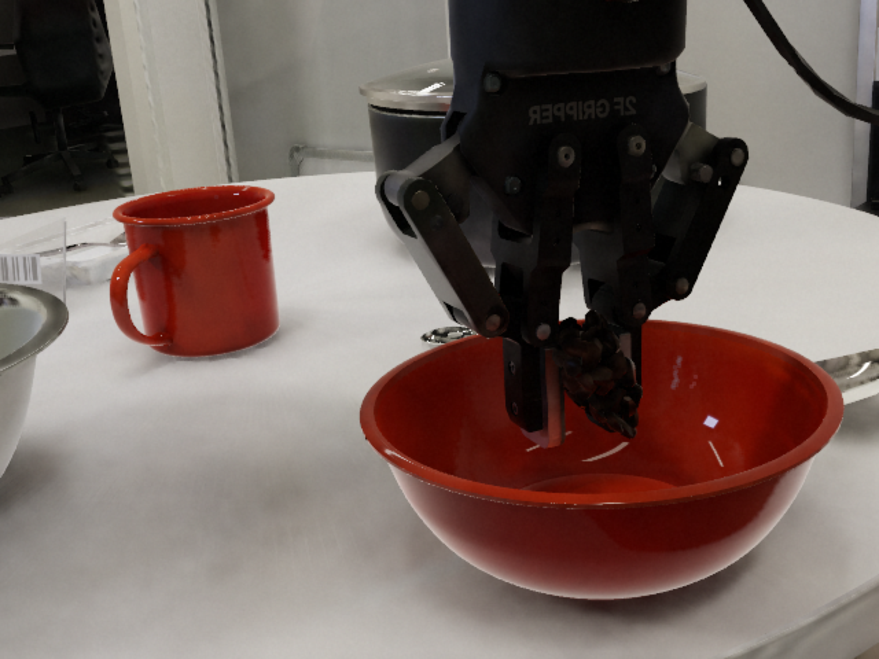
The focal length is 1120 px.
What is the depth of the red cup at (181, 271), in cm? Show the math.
True size: about 9.4 cm
Opposite edges: (111, 275), (274, 268)
Size in the image = sqrt((274 - 111)^2 + (275 - 268)^2) = 163 px
Distance = focal length * true size / size in the image = 1120 * 9.4 / 163 = 64.6 cm
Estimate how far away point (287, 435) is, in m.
0.518
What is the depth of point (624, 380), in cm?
37.2
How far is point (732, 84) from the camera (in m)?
1.606
